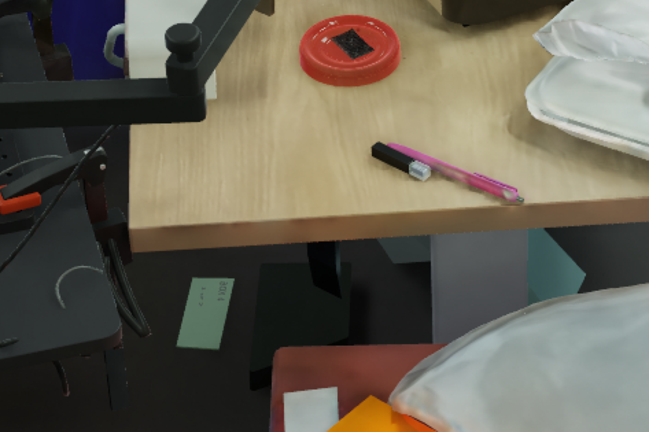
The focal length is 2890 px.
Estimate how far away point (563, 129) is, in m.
2.528
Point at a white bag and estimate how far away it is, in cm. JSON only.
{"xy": [508, 362], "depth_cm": 242.5}
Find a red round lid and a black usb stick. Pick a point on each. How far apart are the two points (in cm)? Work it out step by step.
Red round lid: at (376, 55), depth ~ 262.9 cm
Black usb stick: at (417, 168), depth ~ 249.8 cm
Gap across the image ~ 10.6 cm
Depth gap = 262.9 - 249.8 = 13.1 cm
Straight-line distance = sqrt(gap across the image**2 + depth gap**2) = sqrt(10.6**2 + 13.1**2) = 16.9 cm
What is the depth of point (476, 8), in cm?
265.4
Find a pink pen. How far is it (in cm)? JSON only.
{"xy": [489, 184], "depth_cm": 248.0}
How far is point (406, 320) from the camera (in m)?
3.487
